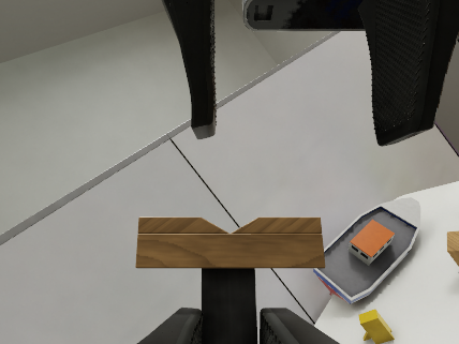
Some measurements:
[INFO] the boat longest dimension: 23.4 cm.
[INFO] shallower of the boat and the block at [226, 274]: The block.
[INFO] camera range to the yellow block at [376, 327]: 37.8 cm.
